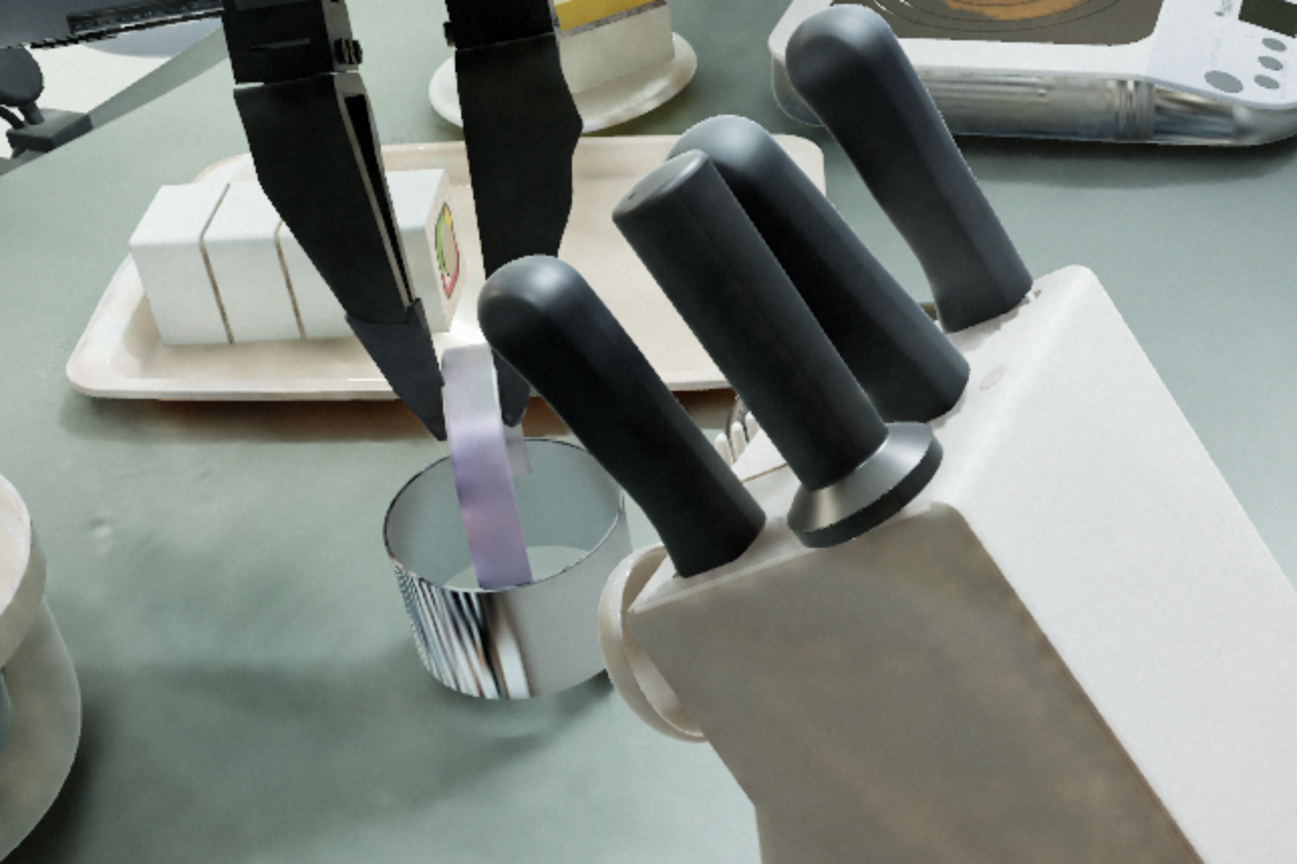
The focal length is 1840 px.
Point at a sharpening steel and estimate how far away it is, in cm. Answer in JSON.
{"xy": [669, 208], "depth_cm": 24.2}
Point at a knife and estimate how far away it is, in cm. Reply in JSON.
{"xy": [699, 536], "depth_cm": 27.8}
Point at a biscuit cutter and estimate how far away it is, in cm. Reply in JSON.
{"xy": [516, 486], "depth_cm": 44.9}
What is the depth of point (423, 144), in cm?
63.8
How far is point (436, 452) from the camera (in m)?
0.516
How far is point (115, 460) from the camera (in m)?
0.527
